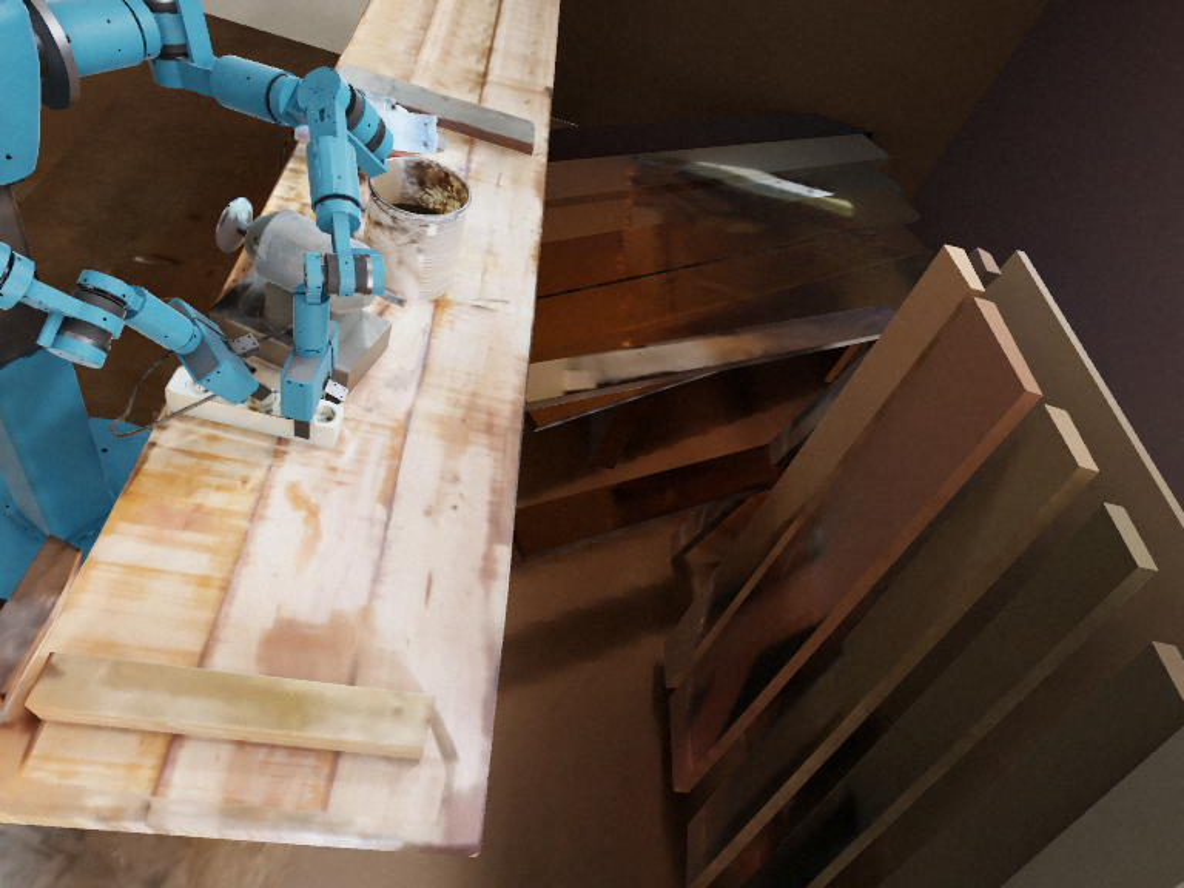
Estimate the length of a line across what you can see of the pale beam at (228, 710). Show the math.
Real span ≈ 7.7 cm
Opposite edges: (226, 738), (233, 672)
Span in pixels = √((233 − 226)² + (738 − 672)²) = 66 px
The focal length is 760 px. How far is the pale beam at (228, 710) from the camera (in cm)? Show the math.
Depth = focal length × real span / span in pixels = 760 × 7.7 / 66 = 88.7 cm
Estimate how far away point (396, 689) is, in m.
1.04
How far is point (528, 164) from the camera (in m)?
1.99
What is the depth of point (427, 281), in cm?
151.1
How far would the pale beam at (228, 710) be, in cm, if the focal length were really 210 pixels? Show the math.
Depth = focal length × real span / span in pixels = 210 × 7.7 / 66 = 24.5 cm
